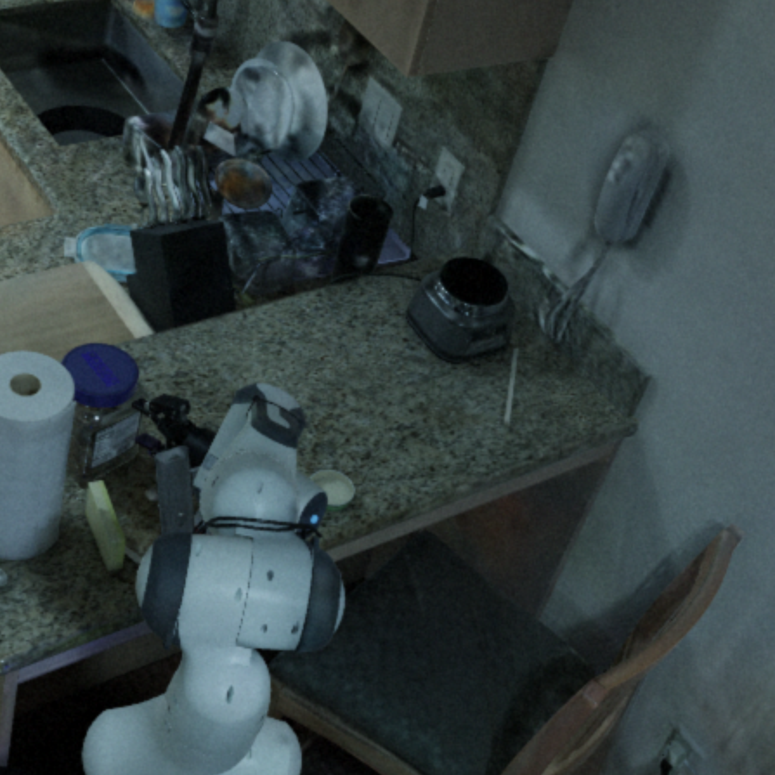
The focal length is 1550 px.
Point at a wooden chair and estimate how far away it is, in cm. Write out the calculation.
Pixel: (403, 703)
Opposite edges: (380, 566), (632, 709)
Span in the image = √((632 - 380)² + (709 - 566)²) = 290 px
Actual span ≈ 50.7 cm
Depth = focal length × actual span / span in the image = 1550 × 50.7 / 290 = 271.0 cm
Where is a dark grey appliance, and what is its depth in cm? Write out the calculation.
Pixel: (439, 307)
Opposite edges: (428, 273), (504, 349)
Span in the image = √((504 - 428)² + (349 - 273)²) = 107 px
Actual span ≈ 19.1 cm
Depth = focal length × actual span / span in the image = 1550 × 19.1 / 107 = 276.7 cm
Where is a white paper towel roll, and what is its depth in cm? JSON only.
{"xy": [16, 385], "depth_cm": 208.7}
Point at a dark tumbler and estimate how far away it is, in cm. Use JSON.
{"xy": [359, 250], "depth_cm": 284.3}
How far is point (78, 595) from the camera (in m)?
2.171
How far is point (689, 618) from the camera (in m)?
2.290
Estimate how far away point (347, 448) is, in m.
2.505
